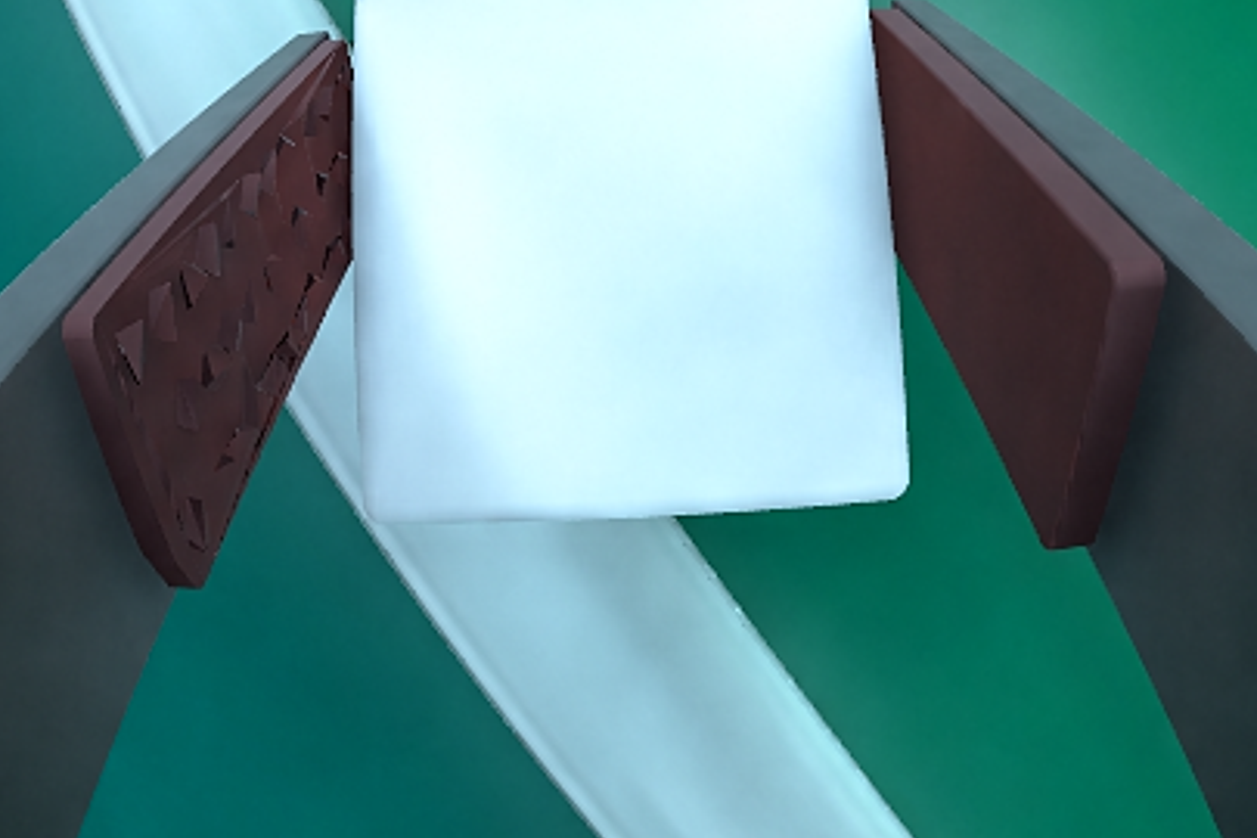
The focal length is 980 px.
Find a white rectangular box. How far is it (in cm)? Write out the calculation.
Location: (718, 128)
Edges: (353, 49), (868, 13)
Size in pixels = √((868 − 353)² + (49 − 13)²) = 516 px
Actual size ≈ 4.9 cm
Distance from the camera = focal length × actual size / size in pixels = 980 × 4.9 / 516 = 9.3 cm
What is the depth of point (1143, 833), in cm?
14.4
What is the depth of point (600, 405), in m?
0.085
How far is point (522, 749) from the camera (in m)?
0.143
